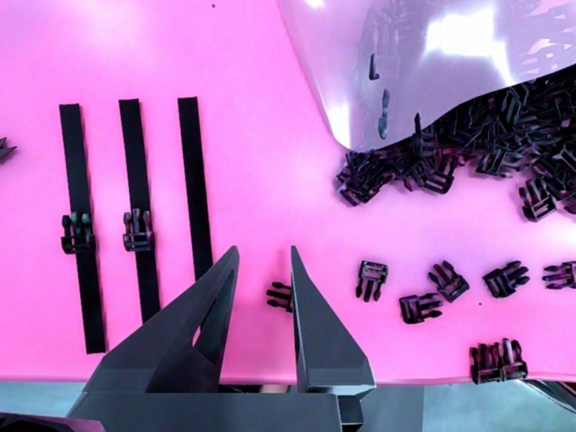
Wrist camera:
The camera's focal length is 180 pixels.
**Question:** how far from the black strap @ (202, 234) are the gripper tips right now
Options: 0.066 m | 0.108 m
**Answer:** 0.066 m

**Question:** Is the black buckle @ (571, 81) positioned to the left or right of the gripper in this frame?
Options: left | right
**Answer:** right

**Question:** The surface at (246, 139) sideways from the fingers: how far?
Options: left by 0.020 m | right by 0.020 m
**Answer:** left by 0.020 m

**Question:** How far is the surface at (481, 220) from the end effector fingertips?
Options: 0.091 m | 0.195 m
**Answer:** 0.195 m

